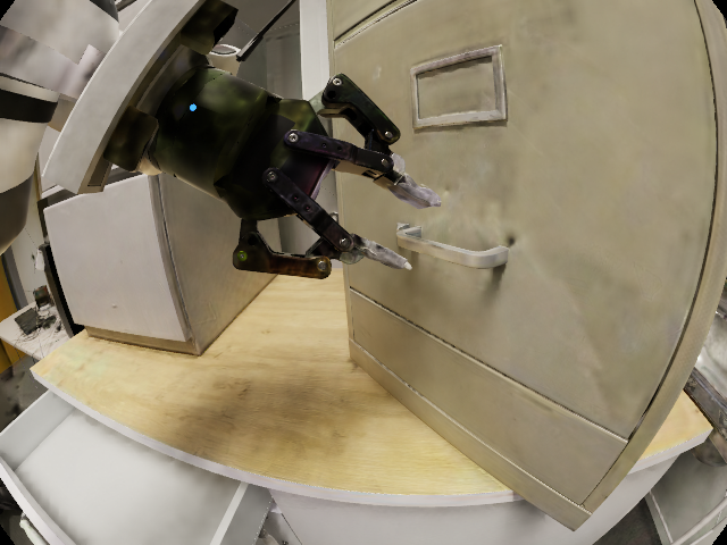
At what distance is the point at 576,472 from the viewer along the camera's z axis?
0.518 ft

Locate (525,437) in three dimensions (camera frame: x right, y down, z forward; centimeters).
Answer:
(13.3, 13.6, 20.1)

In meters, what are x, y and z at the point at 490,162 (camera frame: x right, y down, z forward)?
(0.085, -0.074, 0.184)

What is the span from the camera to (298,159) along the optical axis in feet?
0.55

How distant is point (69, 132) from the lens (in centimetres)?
6.2

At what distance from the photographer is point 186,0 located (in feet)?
0.23

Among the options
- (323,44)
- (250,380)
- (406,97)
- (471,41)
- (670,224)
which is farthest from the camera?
(323,44)

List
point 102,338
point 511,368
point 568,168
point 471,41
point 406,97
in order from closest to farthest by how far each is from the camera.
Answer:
1. point 568,168
2. point 471,41
3. point 511,368
4. point 406,97
5. point 102,338

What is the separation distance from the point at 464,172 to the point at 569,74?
0.343 ft

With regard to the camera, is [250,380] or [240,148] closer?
[240,148]

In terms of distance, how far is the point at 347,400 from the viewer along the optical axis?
37.0 cm

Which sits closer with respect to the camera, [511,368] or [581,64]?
[581,64]

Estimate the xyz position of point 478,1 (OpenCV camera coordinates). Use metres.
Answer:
(0.080, -0.188, 0.141)

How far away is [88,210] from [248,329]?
38.1 centimetres

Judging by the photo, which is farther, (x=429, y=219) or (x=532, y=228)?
(x=429, y=219)

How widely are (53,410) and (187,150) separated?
74.5 centimetres

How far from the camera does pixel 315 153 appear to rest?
0.17 meters

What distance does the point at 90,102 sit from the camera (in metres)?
0.06

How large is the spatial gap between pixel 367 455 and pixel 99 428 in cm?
58.7

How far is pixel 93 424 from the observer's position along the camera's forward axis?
0.41 metres

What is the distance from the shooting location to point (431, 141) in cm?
22.3

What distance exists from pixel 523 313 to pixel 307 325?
1.437 ft

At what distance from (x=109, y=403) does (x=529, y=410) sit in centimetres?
54.8
